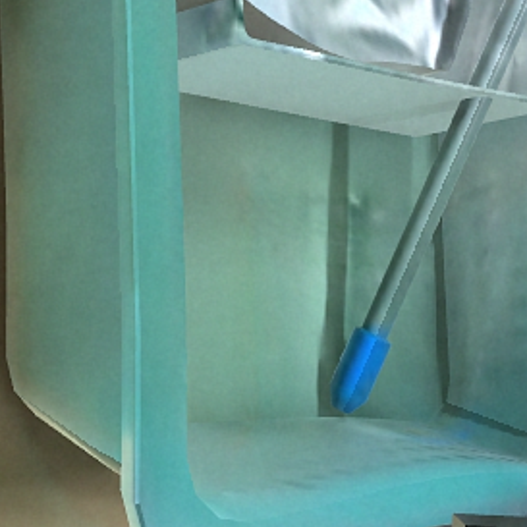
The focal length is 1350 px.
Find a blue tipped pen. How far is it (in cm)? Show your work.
Pixel: (358, 361)
Opposite edges: (340, 410), (477, 96)
Apparent size = √((477 − 340)² + (410 − 96)²) = 343 px
Actual size ≈ 8.4 cm
Depth = focal length × actual size / apparent size = 1350 × 8.4 / 343 = 33.1 cm
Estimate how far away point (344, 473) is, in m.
0.275
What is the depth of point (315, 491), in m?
0.261
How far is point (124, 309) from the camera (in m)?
0.230
